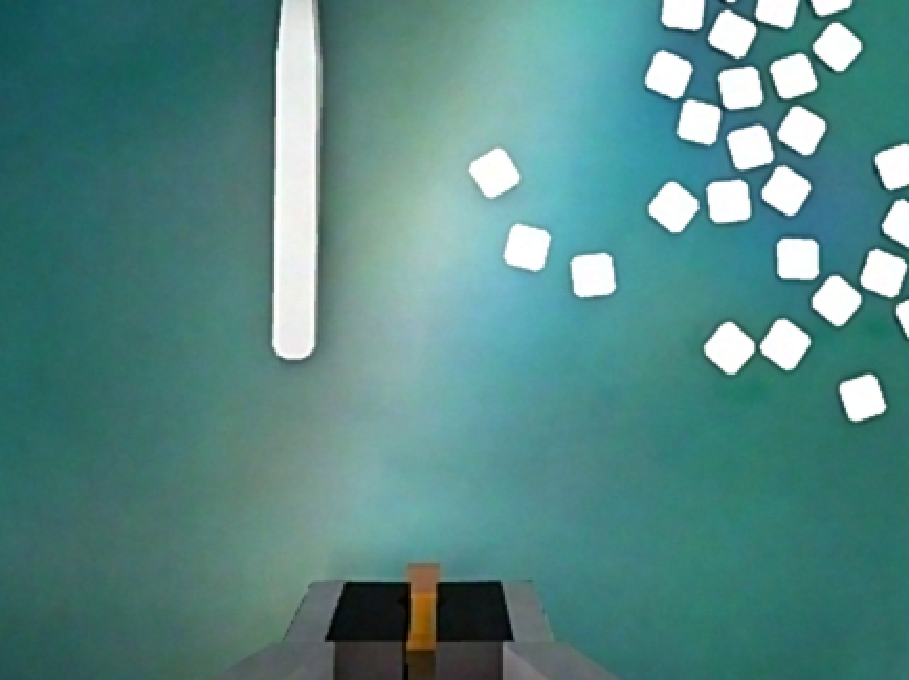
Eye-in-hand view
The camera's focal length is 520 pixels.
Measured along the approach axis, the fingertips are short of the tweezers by 3.3 centimeters.
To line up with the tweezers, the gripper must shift left.
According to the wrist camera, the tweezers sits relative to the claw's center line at 9.5 centimeters up.
